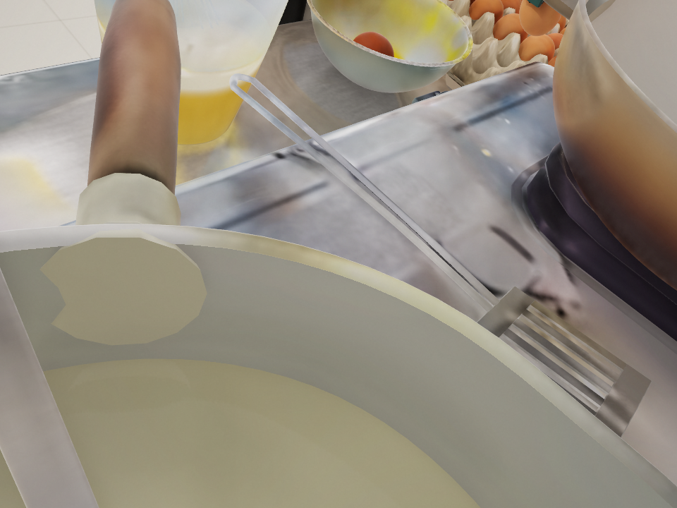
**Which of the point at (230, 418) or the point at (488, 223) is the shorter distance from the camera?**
The point at (230, 418)

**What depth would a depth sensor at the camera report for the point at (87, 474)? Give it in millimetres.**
113 mm

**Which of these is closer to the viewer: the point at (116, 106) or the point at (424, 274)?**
The point at (116, 106)

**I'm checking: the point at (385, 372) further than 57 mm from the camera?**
Yes

